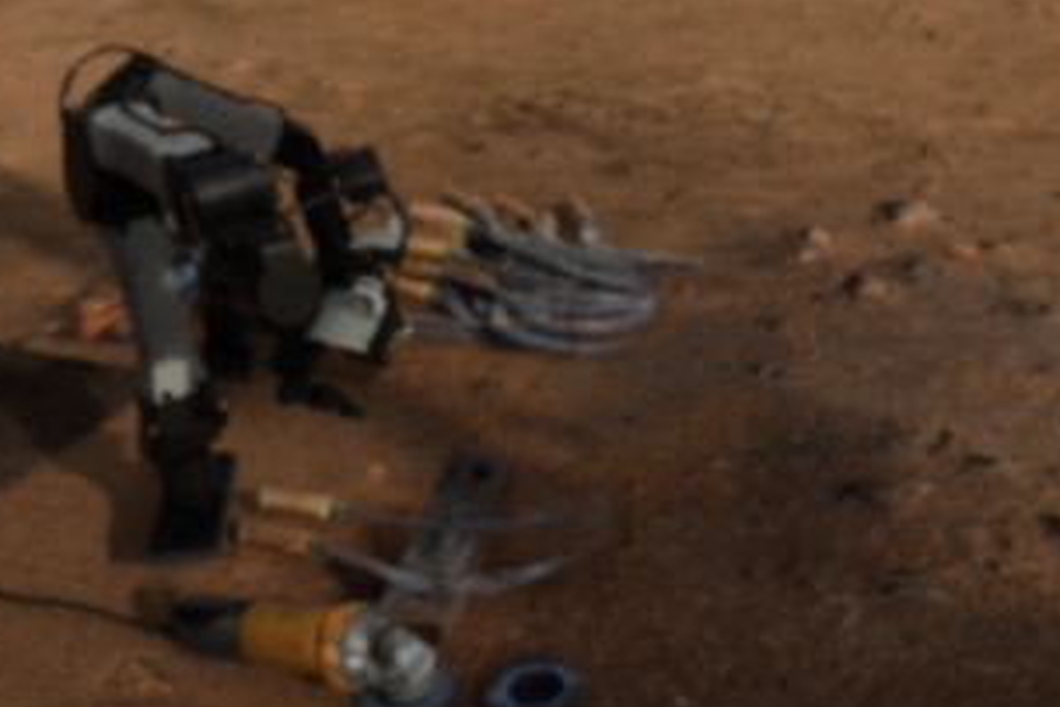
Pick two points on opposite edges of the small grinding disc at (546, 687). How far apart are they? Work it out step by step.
Actual size ~ 9.2 cm
Endpoints: (486, 702), (584, 678)
Size in the image = sqrt((584 - 486)**2 + (702 - 678)**2) = 101 px
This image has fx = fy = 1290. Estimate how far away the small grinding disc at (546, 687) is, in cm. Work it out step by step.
Distance from the camera = focal length * actual size / size in the image = 1290 * 9.2 / 101 = 117.5 cm
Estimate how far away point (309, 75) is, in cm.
354.1
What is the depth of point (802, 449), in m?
1.567
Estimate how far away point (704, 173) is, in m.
2.576
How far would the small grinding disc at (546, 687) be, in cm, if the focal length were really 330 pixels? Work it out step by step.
Distance from the camera = focal length * actual size / size in the image = 330 * 9.2 / 101 = 30.1 cm
